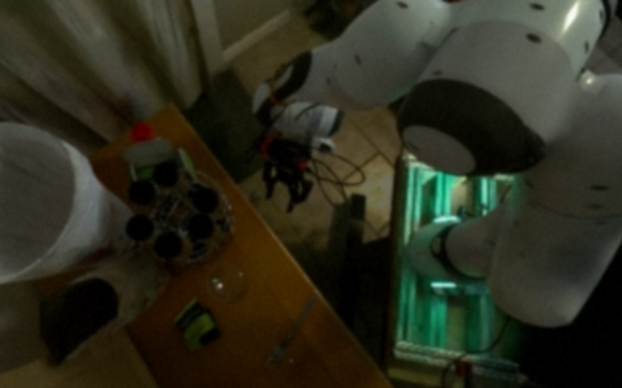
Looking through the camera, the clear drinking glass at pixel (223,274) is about 73.2 cm away.
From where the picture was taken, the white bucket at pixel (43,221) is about 60.9 cm away.
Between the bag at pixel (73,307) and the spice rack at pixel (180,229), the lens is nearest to the bag.
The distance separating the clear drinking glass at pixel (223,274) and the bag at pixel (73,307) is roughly 29.8 cm.
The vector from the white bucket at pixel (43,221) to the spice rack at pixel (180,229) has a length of 28.2 cm.
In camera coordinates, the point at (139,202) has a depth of 52.2 cm.
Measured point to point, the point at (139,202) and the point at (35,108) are 87.9 cm apart.
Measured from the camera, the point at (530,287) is 48.6 cm away.
